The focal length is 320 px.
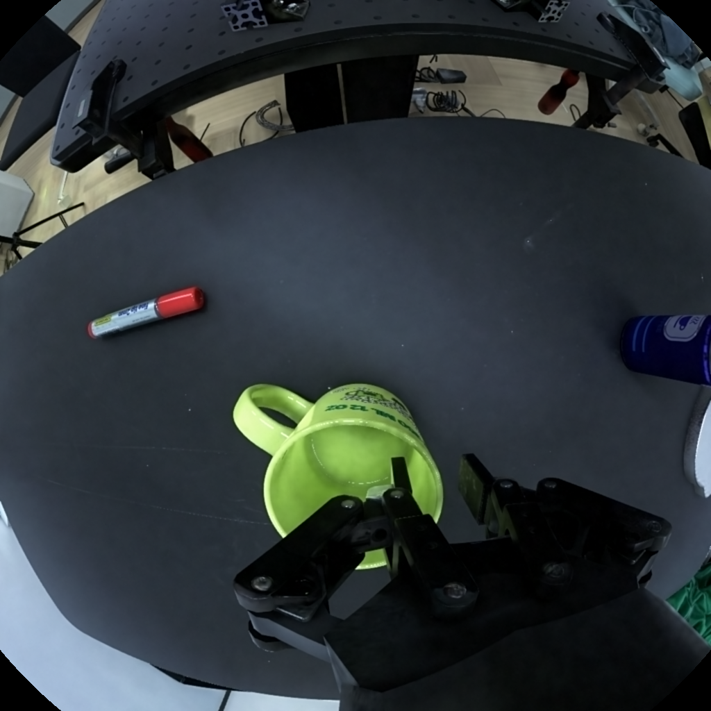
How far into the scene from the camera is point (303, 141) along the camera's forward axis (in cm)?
21.5

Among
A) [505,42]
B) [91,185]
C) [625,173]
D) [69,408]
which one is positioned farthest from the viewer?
[91,185]

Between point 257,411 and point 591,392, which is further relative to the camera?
point 591,392

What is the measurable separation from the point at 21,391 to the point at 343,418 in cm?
45.4

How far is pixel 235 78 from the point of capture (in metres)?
0.171

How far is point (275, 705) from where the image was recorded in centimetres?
54.3

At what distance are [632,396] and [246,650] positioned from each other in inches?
20.75

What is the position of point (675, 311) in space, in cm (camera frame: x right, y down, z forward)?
(33.3, -4.6, 20.8)

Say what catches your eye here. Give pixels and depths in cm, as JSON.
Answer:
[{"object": "blue can", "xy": [678, 348], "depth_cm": 14.4}]

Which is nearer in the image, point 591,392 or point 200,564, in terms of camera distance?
point 591,392

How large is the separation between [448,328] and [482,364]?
37mm

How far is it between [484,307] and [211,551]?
331 millimetres

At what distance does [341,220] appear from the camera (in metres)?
0.220

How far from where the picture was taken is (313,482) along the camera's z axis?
0.208m

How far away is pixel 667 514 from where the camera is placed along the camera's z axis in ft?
0.740

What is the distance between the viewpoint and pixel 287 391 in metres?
0.209

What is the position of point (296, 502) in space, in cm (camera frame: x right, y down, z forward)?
(-3.4, 8.6, 17.1)

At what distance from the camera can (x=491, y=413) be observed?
0.742 feet
